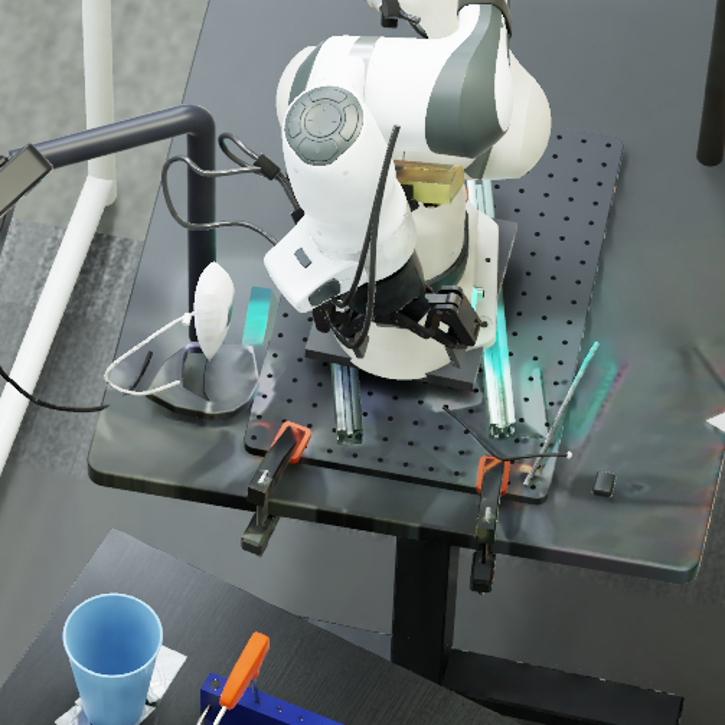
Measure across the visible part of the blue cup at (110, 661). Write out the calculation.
Physical size: about 8.4 cm
Opposite edges: (64, 649), (152, 673)
Apparent size = sqrt((152 - 64)^2 + (673 - 649)^2) = 91 px
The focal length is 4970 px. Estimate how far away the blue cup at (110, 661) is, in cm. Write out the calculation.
Depth = focal length * physical size / apparent size = 4970 * 8.4 / 91 = 458.8 cm
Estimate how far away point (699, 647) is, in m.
5.792
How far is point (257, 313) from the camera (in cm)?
482.7
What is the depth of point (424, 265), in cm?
476.5
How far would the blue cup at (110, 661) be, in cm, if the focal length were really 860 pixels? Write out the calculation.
Depth = focal length * physical size / apparent size = 860 * 8.4 / 91 = 79.4 cm
